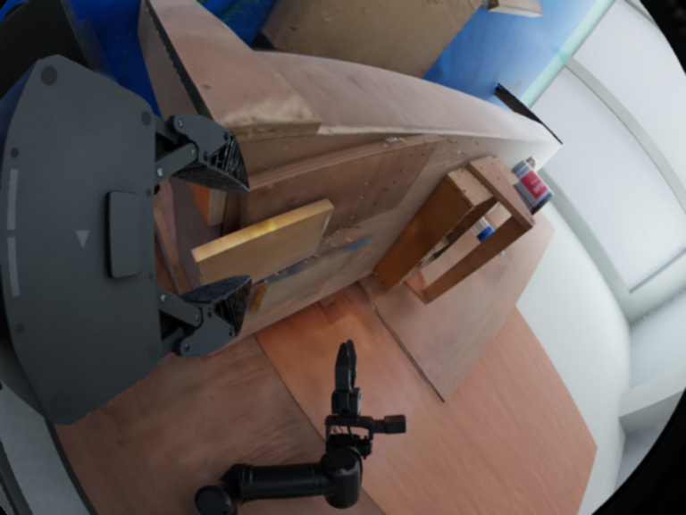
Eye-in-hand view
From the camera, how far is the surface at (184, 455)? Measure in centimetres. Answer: The camera is 51.1 centimetres from the surface at (184, 455).
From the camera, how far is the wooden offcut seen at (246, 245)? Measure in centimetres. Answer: The camera is 28.4 centimetres from the wooden offcut seen at (246, 245).
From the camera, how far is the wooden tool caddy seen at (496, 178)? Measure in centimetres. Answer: The camera is 60.1 centimetres from the wooden tool caddy seen at (496, 178).
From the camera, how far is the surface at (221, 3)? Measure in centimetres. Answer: The camera is 53.3 centimetres from the surface at (221, 3).
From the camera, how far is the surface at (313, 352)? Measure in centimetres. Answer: The camera is 80.3 centimetres from the surface at (313, 352).
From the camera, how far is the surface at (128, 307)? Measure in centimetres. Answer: The camera is 6.1 centimetres from the surface at (128, 307).
